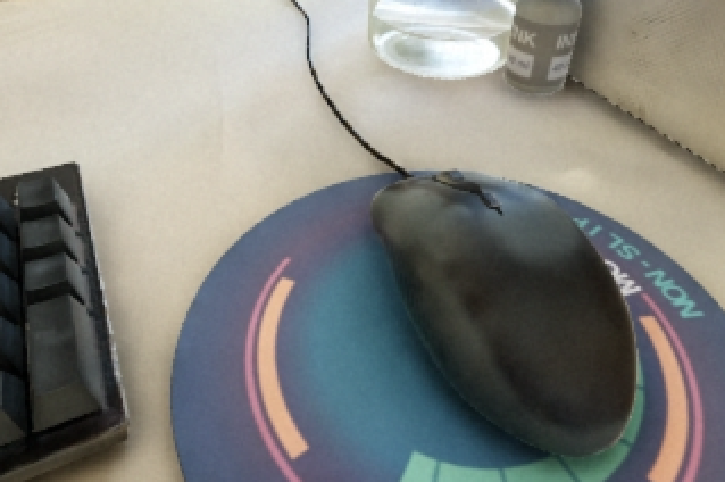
**Does the black mouse @ x=507, y=348 stretch wider than 30 mm? Return JSON.**
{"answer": true}

**What distance separates the black mouse @ x=507, y=348 from the small bottle @ x=544, y=73 (mm)? Return JSON.**
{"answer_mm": 212}

**Tell me: the small bottle @ x=544, y=73 or the black mouse @ x=507, y=348, which is nearer the camera? Return JSON.**
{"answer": "black mouse"}

**Report the longest visible dimension of the black mouse @ x=507, y=348. [mm] Return JSON.**
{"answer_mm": 105}

